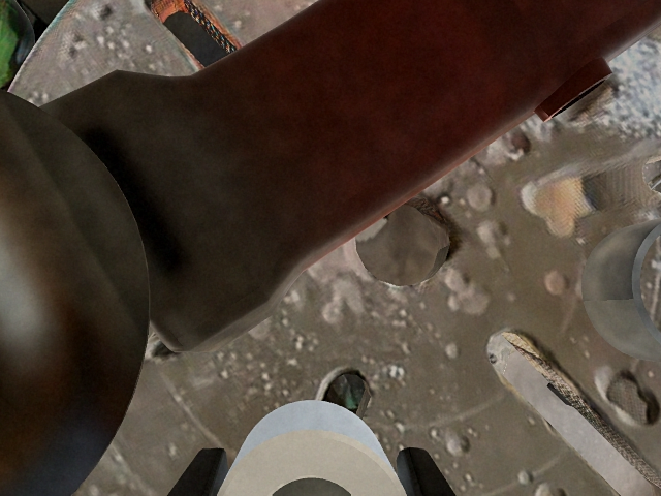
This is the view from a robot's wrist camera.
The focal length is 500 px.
> Check whether the grey metal ring fitting located at (605, 311) lies at a greater depth than the spot at pixel (419, 157). Write 1 for yes and 0 for no.
1
> How far away from the viewer does the spot at pixel (514, 88) sit?
113 millimetres
> What is the distance between the camera and the spot at pixel (54, 190)?
82 millimetres
> Is the spot at pixel (71, 333) more than 120 millimetres from where the picture was taken? Write 1 for yes and 0 for no.
0
> Can you tell how far the spot at pixel (24, 488) is from the camera?
73 millimetres
> In this picture, how far from the camera is the spot at pixel (264, 438)?
87 millimetres
> The spot at pixel (136, 189) is how far from the camera?
94 millimetres
